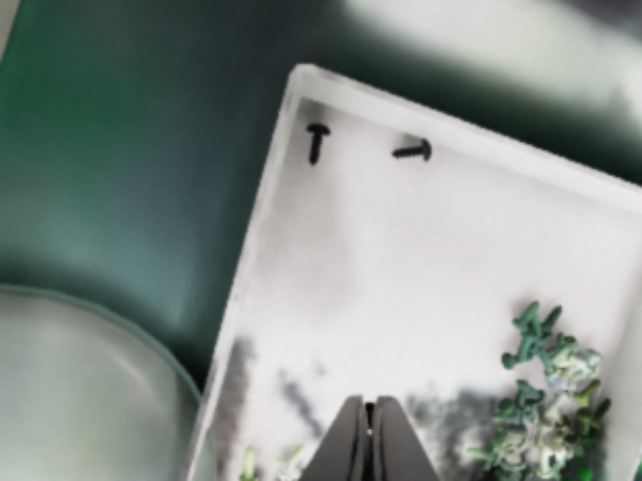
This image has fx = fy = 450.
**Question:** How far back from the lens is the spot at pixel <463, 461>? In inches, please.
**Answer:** ~4.9 in

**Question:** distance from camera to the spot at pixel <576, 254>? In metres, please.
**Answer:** ~0.118 m

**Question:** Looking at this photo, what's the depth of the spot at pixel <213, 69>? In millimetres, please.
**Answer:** ~104 mm

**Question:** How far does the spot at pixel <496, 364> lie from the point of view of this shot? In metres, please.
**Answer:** ~0.121 m

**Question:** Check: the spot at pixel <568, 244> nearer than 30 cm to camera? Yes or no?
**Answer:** yes

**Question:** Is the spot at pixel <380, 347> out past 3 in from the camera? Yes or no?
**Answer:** yes

